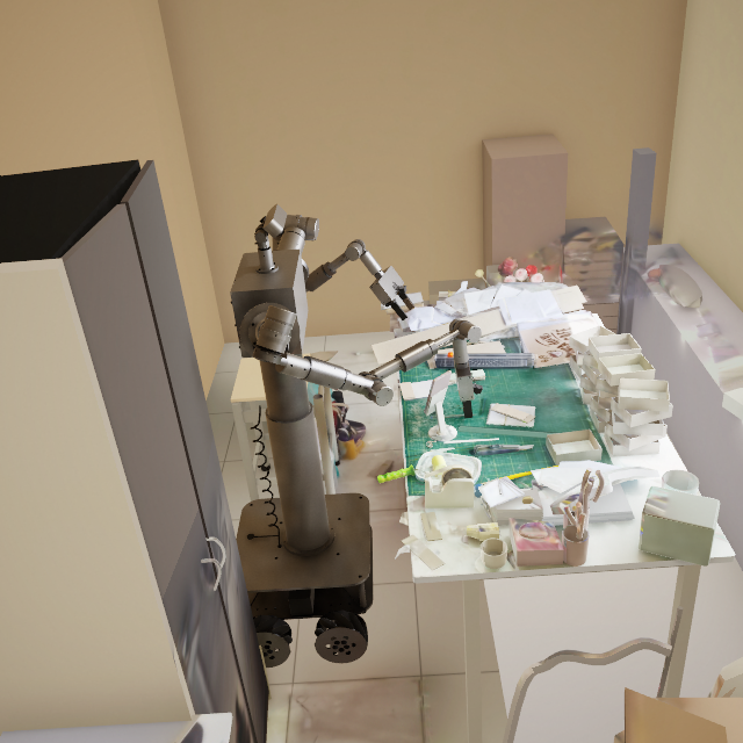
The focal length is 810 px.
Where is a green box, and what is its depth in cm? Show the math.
Position in the image: (677, 527)
Edge pixels: (671, 558), (685, 492)
Size in the image = √((685 - 671)² + (558 - 492)²) = 67 px
True size ≈ 16.6 cm
Depth = focal length · true size / size in the image = 810 · 16.6 / 67 = 200.7 cm
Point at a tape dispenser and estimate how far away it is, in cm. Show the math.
Position in the image: (455, 477)
Edge pixels: (424, 486), (473, 486)
Size in the image = 473 - 424 = 49 px
True size ≈ 13.1 cm
Depth = focal length · true size / size in the image = 810 · 13.1 / 49 = 216.6 cm
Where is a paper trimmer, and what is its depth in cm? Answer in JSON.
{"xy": [489, 360], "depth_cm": 287.7}
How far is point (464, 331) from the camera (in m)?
2.397
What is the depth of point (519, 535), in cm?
203.2
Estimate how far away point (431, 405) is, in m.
2.476
